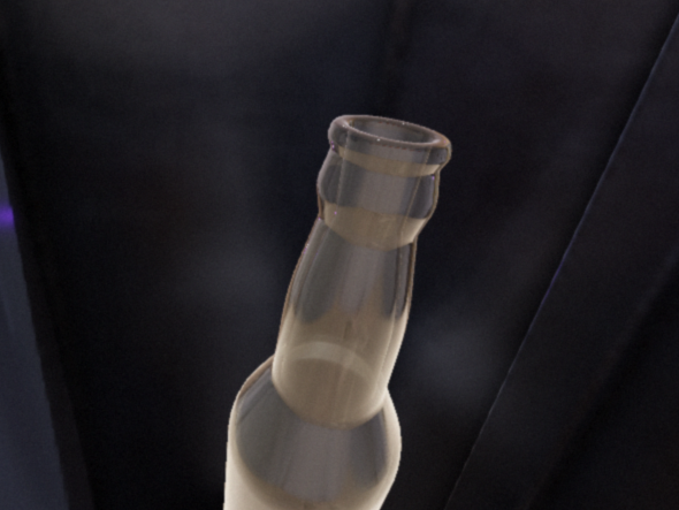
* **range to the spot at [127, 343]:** 142 mm
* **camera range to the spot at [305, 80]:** 137 mm
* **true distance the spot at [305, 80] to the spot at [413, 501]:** 174 mm
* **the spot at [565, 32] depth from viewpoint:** 99 mm
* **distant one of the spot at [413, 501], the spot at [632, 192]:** the spot at [413, 501]
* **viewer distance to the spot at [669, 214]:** 80 mm
